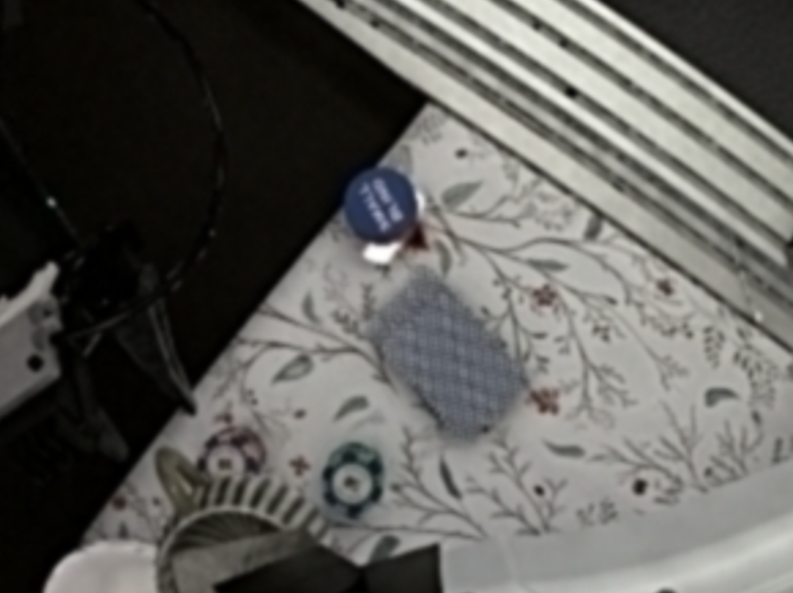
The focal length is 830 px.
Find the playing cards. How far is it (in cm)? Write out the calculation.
Location: (433, 348)
Edges: (413, 318), (497, 413)
Apparent size = √((497 − 413)² + (413 − 318)²) = 127 px
Actual size ≈ 8.9 cm
Depth = focal length × actual size ÷ apparent size = 830 × 8.9 ÷ 127 = 58.2 cm
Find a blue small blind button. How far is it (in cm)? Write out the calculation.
Location: (378, 195)
Edges: (344, 203), (418, 203)
Apparent size = 418 − 344 = 74 px
Actual size ≈ 5.0 cm
Depth = focal length × actual size ÷ apparent size = 830 × 5.0 ÷ 74 = 56.1 cm
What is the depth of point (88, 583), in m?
0.541
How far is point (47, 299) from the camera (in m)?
0.302
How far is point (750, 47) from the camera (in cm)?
142.7
